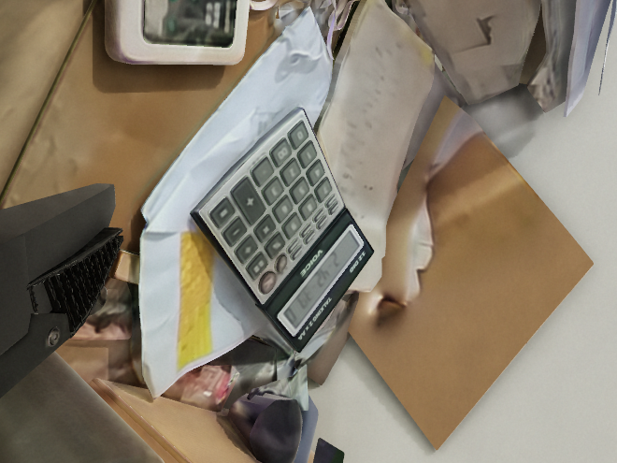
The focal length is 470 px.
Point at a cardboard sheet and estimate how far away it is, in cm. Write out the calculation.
Position in the image: (467, 275)
Opposite edges: (368, 359), (522, 176)
Size in pixels = √((522 − 368)² + (359 − 176)²) = 239 px
Actual size ≈ 26.3 cm
Depth = focal length × actual size / size in pixels = 470 × 26.3 / 239 = 51.7 cm
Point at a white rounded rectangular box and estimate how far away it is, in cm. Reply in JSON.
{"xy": [207, 13], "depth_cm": 28.2}
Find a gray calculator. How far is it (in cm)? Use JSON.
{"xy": [281, 213], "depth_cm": 38.6}
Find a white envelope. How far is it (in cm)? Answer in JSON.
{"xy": [209, 321], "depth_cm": 38.1}
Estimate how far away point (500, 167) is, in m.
0.537
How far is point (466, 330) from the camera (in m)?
0.479
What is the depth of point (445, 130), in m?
0.577
